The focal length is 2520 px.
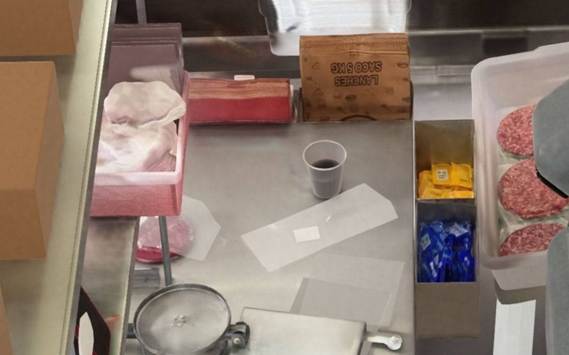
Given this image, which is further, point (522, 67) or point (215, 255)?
point (522, 67)

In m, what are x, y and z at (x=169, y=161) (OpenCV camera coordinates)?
(-0.170, -0.024, 3.719)

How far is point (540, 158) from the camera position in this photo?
10.928ft

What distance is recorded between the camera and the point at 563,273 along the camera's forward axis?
11.662 ft

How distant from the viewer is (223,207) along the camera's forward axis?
4.322 m

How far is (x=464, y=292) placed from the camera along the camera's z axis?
417.7cm

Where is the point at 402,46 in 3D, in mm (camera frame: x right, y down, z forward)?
(208, -232, 4438)

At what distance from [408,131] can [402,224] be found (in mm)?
237

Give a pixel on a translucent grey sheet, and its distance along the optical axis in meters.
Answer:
(325,287), 4.161 meters

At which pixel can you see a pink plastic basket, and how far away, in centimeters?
(154, 204), 368.6 centimeters

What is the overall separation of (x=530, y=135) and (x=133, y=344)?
0.929 m

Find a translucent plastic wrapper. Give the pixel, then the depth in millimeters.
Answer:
[319, 226], 4273 millimeters

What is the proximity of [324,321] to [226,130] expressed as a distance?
1.753 feet

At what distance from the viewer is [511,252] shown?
4.387 meters

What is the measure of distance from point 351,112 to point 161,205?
90.4cm

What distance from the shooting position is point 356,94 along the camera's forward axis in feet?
14.770

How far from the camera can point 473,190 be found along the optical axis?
4.517 m

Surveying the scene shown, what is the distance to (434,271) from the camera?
4248mm

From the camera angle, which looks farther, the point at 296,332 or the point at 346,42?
the point at 346,42

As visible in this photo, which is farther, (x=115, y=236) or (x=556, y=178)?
(x=115, y=236)
